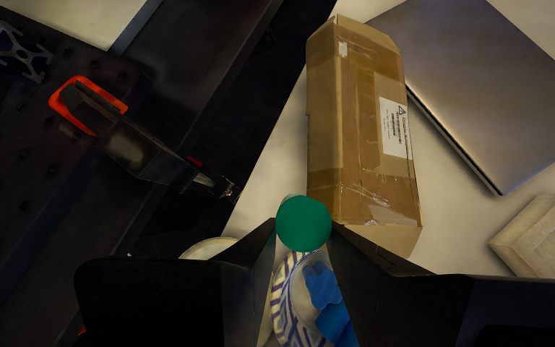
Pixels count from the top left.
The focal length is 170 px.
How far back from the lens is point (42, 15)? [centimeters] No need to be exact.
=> 14
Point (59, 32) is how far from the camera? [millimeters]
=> 134
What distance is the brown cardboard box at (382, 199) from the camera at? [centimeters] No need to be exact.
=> 18
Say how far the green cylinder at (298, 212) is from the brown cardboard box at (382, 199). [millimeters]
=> 139
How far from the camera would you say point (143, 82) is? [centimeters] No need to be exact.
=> 13
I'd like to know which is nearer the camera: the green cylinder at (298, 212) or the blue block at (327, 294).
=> green cylinder
